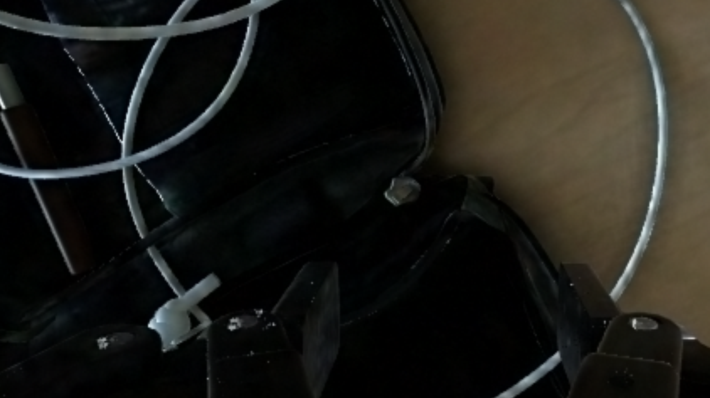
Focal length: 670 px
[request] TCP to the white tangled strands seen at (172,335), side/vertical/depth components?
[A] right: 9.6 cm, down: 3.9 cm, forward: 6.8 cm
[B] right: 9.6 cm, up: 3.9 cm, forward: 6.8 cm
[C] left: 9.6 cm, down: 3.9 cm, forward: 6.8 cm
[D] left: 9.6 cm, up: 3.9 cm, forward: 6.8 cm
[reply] C
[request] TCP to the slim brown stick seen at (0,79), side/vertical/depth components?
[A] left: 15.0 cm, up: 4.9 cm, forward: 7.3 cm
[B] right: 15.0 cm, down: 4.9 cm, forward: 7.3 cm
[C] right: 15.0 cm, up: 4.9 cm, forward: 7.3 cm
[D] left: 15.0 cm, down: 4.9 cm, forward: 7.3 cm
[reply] A
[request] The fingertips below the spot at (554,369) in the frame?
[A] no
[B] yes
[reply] A
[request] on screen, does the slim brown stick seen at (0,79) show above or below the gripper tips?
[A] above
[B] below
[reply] A
